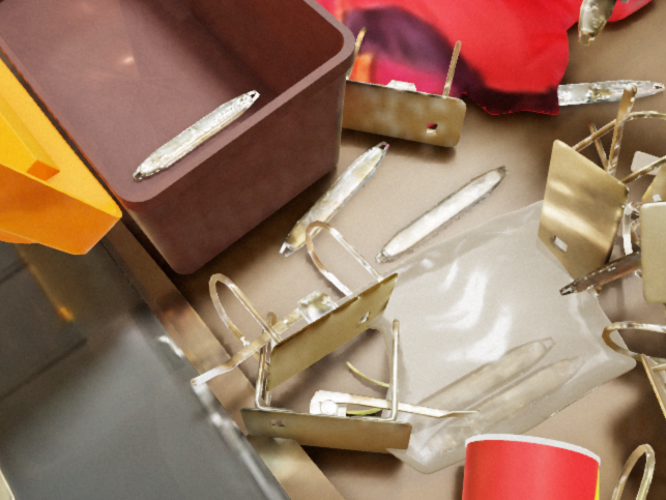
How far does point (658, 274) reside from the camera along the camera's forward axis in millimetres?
392

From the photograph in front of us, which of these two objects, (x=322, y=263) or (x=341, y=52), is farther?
(x=322, y=263)

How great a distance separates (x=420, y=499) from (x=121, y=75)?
398 mm

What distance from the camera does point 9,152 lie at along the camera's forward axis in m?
0.36

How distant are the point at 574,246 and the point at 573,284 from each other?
0.03 m

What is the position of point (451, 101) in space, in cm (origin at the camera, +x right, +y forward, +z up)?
(8.0, 47.5, 10.1)

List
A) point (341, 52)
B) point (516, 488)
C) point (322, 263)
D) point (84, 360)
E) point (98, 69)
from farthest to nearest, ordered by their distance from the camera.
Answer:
point (98, 69)
point (322, 263)
point (84, 360)
point (341, 52)
point (516, 488)

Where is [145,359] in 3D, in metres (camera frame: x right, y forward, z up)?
(-0.118, 0.428, -0.069)

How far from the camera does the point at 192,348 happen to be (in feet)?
1.48

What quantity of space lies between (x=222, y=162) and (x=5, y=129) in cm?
12.2

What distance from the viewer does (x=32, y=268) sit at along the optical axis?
1.489 ft

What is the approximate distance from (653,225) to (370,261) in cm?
17.7

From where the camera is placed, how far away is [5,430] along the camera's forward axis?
40.6 cm

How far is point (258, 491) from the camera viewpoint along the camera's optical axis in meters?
0.40

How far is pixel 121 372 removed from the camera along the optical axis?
1.392ft

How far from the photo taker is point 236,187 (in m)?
0.43

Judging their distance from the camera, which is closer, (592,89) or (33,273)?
(33,273)
